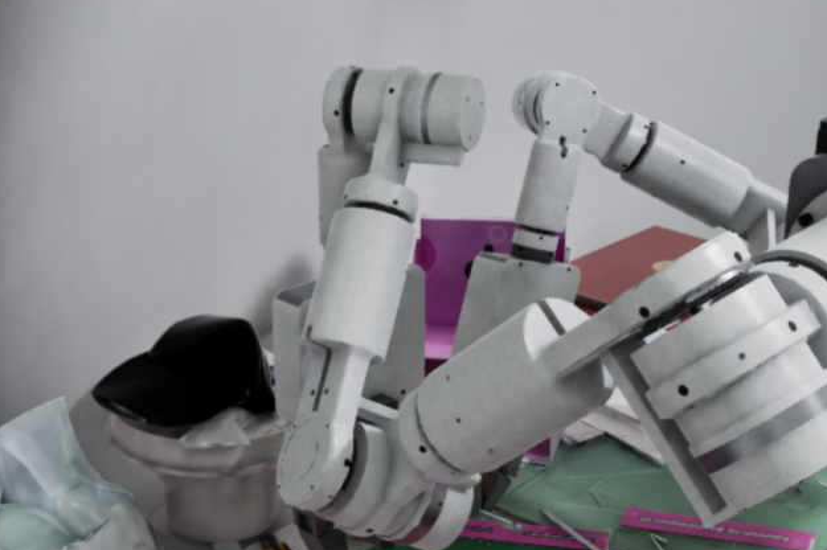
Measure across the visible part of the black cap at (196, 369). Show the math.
Physical span ≈ 19.5 cm
Edge pixels: (94, 386), (267, 359)
Span in the image = √((267 − 94)² + (386 − 359)²) = 175 px
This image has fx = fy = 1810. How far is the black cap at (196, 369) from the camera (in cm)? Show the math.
Distance from the camera = focal length × physical span / span in the image = 1810 × 19.5 / 175 = 201.7 cm
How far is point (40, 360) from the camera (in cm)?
209.3
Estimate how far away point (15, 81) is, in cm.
195.2
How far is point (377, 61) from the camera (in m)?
2.355
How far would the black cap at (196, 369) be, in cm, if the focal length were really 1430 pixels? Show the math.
Distance from the camera = focal length × physical span / span in the image = 1430 × 19.5 / 175 = 159.3 cm
